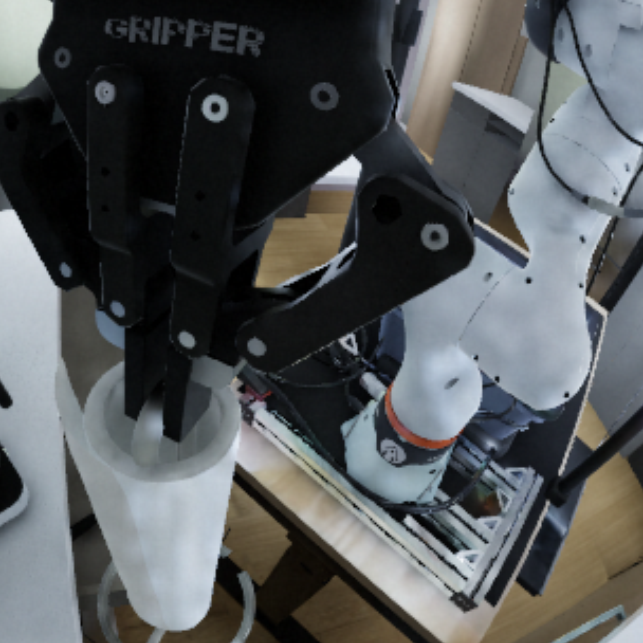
Of point (94, 375) and the kitchen paper holder at (250, 605), nearest the camera position is the kitchen paper holder at (250, 605).
The distance between the lens and point (282, 56) is 8 centimeters.
The z-distance from the camera to point (3, 170) is 10 centimeters.
From where the picture was taken, point (47, 263) is about 11 centimeters away.
